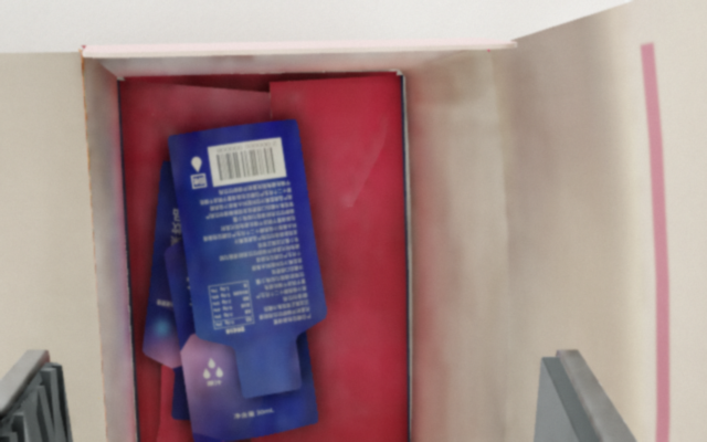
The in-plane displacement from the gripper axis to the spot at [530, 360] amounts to 76 mm right and 73 mm down.
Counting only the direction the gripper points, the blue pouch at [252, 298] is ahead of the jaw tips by 234 mm.
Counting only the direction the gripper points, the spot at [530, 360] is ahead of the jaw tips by 142 mm.
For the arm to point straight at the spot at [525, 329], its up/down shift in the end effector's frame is 64 mm down.
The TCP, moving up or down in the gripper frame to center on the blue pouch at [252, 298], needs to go 91 mm down.
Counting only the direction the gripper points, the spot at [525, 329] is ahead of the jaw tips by 150 mm.
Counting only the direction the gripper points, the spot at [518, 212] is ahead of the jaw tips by 163 mm.
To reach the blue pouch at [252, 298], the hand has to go left.
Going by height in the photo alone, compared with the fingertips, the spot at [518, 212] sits higher.
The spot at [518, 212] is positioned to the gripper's right.
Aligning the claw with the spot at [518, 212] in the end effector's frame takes 72 mm right and 21 mm down.
